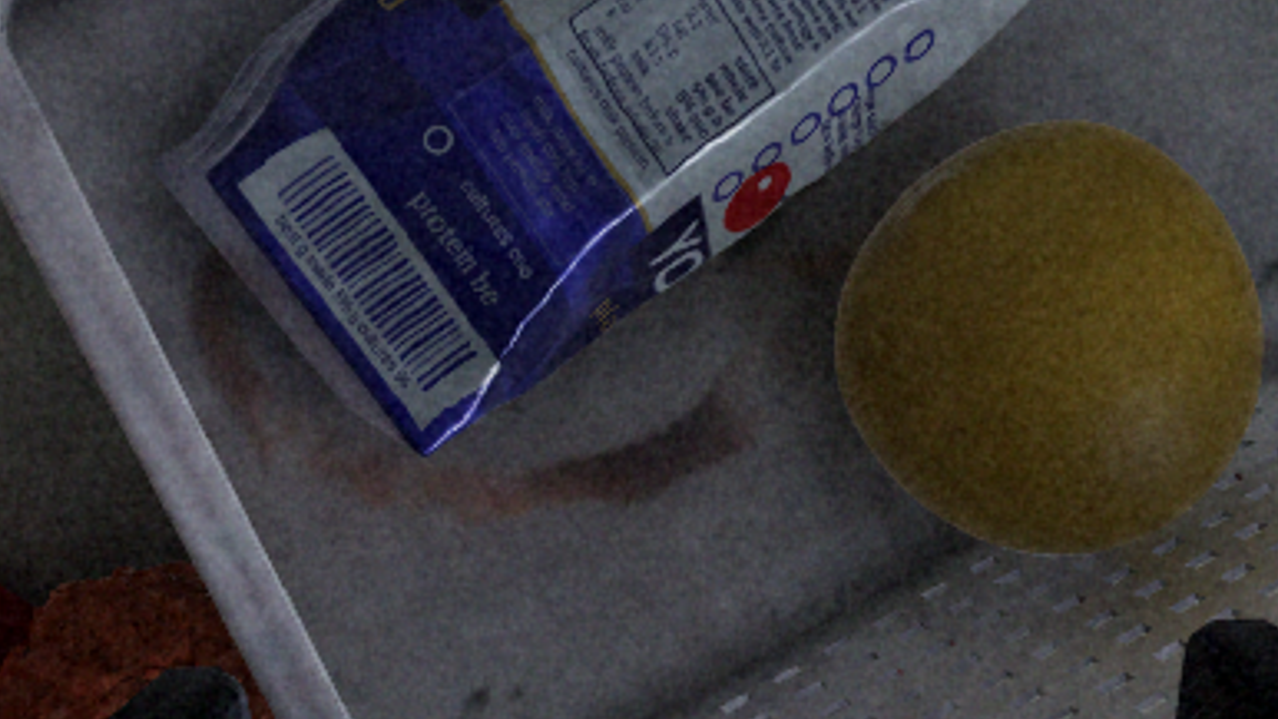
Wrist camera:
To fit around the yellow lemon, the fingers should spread 58 mm.
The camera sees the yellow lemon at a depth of 204 mm.
